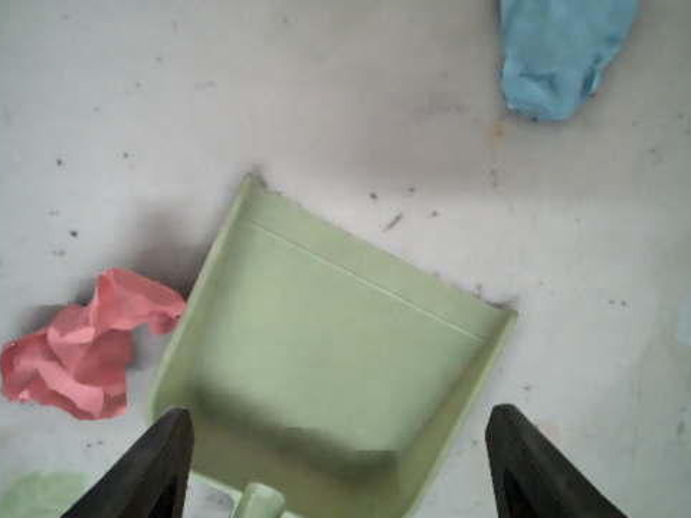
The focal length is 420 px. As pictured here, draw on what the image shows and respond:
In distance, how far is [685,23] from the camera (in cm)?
17.3

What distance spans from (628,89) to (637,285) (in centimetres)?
8.6

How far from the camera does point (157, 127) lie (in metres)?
0.170

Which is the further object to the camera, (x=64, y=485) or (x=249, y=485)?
(x=64, y=485)

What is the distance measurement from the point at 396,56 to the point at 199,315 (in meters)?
0.132

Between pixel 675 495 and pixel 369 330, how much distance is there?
17.7cm

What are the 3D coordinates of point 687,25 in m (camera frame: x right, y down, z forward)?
(0.145, -0.099, 0.173)

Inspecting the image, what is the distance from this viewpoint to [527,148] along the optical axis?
177mm

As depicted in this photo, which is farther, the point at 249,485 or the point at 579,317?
the point at 579,317

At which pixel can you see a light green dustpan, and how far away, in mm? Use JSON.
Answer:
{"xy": [369, 363], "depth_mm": 185}

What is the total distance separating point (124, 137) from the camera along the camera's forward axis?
0.170m

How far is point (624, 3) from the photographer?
15.6 cm

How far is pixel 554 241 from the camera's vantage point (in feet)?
0.600

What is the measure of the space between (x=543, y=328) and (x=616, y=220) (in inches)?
2.28

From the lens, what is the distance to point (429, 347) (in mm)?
185

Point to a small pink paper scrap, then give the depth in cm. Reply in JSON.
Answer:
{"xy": [48, 374], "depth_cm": 16.3}

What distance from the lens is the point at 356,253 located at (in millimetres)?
179

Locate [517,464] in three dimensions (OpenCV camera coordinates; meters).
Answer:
(0.035, 0.041, 0.083)
